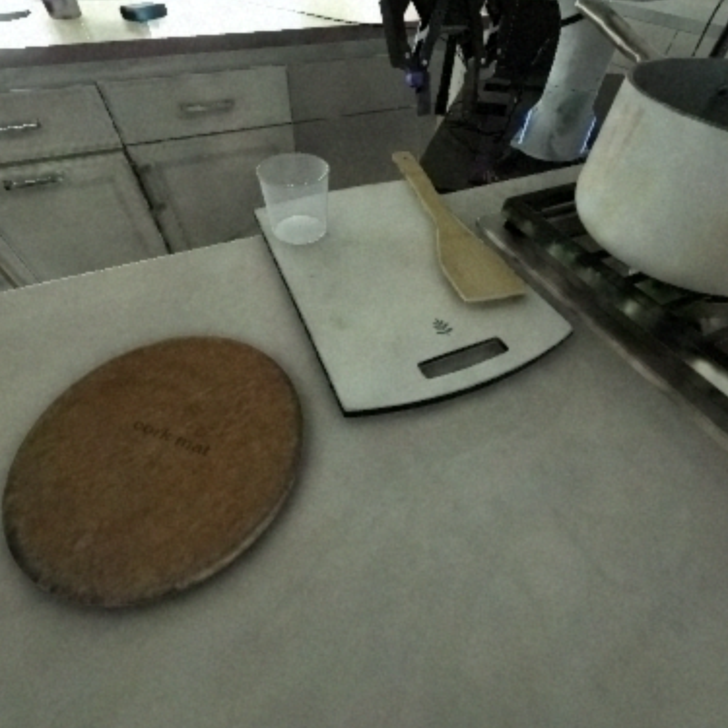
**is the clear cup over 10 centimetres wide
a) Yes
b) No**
b) No

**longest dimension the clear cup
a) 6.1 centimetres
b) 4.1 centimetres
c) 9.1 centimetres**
c) 9.1 centimetres

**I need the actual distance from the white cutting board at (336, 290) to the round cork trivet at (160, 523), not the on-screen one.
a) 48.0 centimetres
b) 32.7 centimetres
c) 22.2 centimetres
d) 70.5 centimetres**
c) 22.2 centimetres

